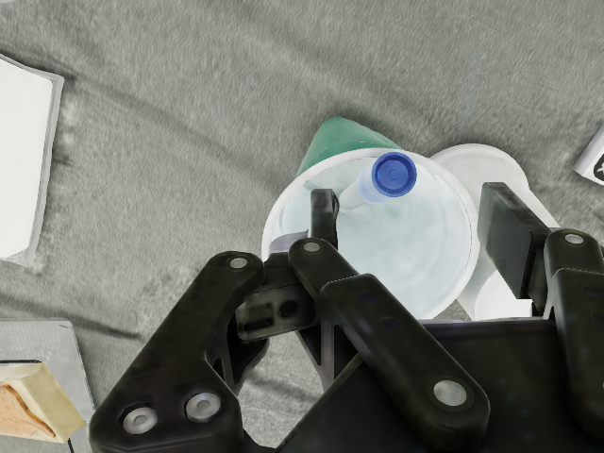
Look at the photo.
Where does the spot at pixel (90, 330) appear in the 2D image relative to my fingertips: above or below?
below
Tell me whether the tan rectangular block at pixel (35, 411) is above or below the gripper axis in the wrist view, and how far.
17.9cm down
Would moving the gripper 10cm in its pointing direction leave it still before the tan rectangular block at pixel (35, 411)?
no
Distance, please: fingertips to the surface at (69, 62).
23.7cm
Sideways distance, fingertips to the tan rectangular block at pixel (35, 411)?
21.0cm to the left
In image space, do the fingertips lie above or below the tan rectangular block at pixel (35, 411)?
above
